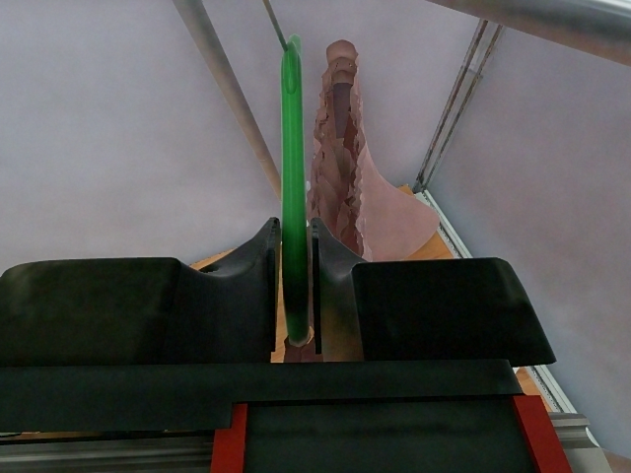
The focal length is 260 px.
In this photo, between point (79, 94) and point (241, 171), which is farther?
point (241, 171)

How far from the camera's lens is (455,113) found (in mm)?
495

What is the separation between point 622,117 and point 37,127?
655 mm

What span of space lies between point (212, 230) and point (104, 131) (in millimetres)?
288

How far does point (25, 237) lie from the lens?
16.79 inches

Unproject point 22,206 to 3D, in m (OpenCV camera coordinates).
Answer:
(-0.421, -0.043, 0.377)

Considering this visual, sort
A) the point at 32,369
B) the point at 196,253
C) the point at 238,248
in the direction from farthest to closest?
the point at 196,253
the point at 238,248
the point at 32,369

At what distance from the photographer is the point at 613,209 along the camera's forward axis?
1.076ft

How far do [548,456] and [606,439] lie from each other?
73.8cm

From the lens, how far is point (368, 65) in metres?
0.377

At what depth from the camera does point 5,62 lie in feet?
0.804

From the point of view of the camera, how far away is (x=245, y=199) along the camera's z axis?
1.762 ft

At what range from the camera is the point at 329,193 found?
9.84 inches

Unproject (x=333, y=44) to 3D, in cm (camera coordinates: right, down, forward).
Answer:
(1.8, -19.3, 26.4)

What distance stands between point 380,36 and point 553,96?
24.3 cm

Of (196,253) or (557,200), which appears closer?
(557,200)

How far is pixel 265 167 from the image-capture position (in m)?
0.374
